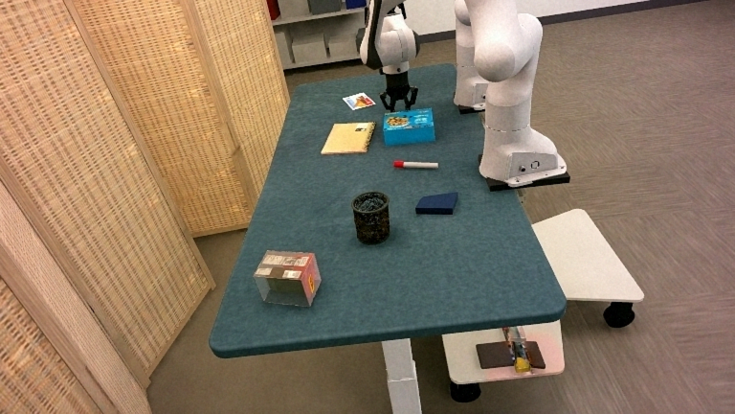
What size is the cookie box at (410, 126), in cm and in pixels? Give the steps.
True size ≈ 15.8 cm
Endpoints: (383, 129), (433, 124)
Apparent size = √((433 − 383)² + (129 − 124)²) = 50 px
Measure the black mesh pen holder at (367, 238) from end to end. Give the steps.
True size ≈ 13.1 cm
Endpoints: (370, 190), (371, 245)
Apparent size = √((371 − 370)² + (245 − 190)²) = 55 px
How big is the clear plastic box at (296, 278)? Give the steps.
True size ≈ 14.9 cm
Endpoints: (253, 275), (321, 280)
Apparent size = √((321 − 253)² + (280 − 275)²) = 68 px
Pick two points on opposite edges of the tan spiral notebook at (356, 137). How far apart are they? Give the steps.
True size ≈ 15.8 cm
Endpoints: (327, 139), (372, 137)
Apparent size = √((372 − 327)² + (139 − 137)²) = 45 px
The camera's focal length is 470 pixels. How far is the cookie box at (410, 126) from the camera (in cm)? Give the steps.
Depth = focal length × true size ÷ apparent size = 470 × 15.8 ÷ 50 = 148.5 cm
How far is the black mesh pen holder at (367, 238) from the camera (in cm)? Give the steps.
Depth = focal length × true size ÷ apparent size = 470 × 13.1 ÷ 55 = 111.9 cm
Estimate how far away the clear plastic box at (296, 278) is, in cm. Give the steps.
Depth = focal length × true size ÷ apparent size = 470 × 14.9 ÷ 68 = 103.0 cm
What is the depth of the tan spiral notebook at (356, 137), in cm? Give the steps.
Depth = focal length × true size ÷ apparent size = 470 × 15.8 ÷ 45 = 165.0 cm
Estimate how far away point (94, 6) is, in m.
1.85
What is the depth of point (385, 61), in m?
1.39
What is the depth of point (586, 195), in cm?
238.2
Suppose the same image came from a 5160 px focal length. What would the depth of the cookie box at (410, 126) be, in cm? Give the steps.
Depth = focal length × true size ÷ apparent size = 5160 × 15.8 ÷ 50 = 1630.6 cm
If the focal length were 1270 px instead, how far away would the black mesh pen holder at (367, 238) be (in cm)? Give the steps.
Depth = focal length × true size ÷ apparent size = 1270 × 13.1 ÷ 55 = 302.5 cm
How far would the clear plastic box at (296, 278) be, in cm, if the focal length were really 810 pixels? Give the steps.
Depth = focal length × true size ÷ apparent size = 810 × 14.9 ÷ 68 = 177.5 cm
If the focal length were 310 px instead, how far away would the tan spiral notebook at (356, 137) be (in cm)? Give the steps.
Depth = focal length × true size ÷ apparent size = 310 × 15.8 ÷ 45 = 108.8 cm
